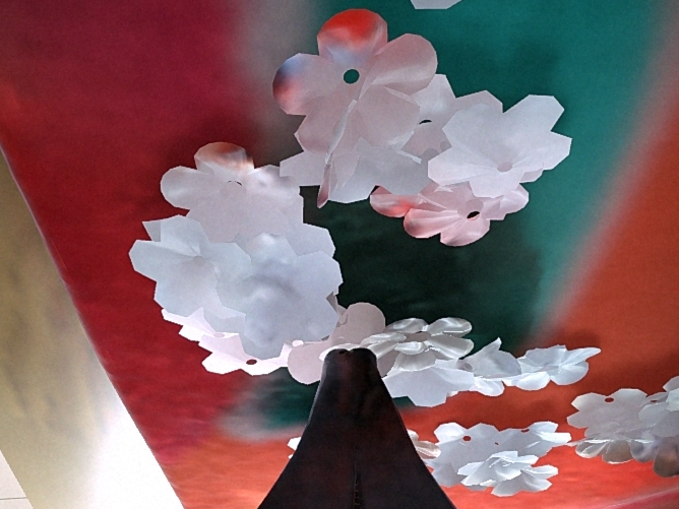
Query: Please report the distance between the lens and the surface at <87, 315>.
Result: 14.4 cm
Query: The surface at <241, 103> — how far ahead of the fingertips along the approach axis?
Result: 0.6 cm
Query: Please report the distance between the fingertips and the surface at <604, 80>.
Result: 6.6 cm
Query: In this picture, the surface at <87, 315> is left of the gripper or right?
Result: left
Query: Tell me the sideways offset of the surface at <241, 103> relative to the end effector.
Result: left by 1.7 cm
